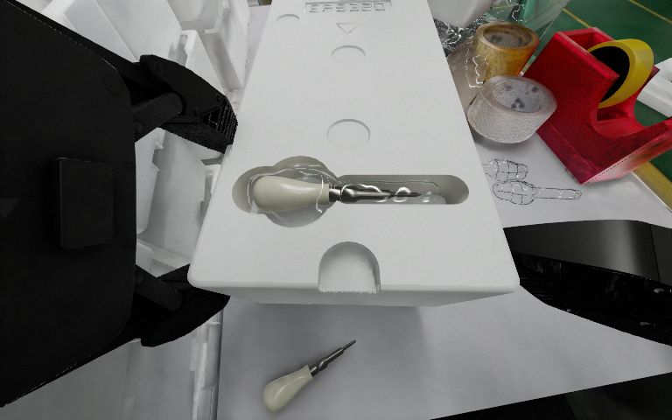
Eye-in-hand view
Q1. Between the clear tape roll near column 521, row 97 and the cream handled screwdriver near column 274, row 402, which is nearer the lens?
A1. the cream handled screwdriver

Q2. What's the range from the camera to the clear cover near column 523, row 192, in centimetres?
A2. 31.3 cm

Q3. From where this photo was taken, how far away is the amber tape roll near column 501, row 52, in centimetres?
A3. 33.6 cm

Q4. Depth estimate for the large red tape dispenser near column 583, row 77, please. Report lengths in centimetres.
A4. 30.4 cm

Q5. Check if the spot at pixel column 440, row 50 is closer to camera than the white foam insert near column 374, row 223. Answer yes or no.
A5. no

Q6. How much farther than the spot at pixel column 227, row 118 is the spot at pixel column 612, row 56 from the camera, in centimetres?
A6. 14.5 cm

Q7. distance camera the spot at pixel column 483, row 273
Report lengths in centimetres.
A7. 10.8 cm

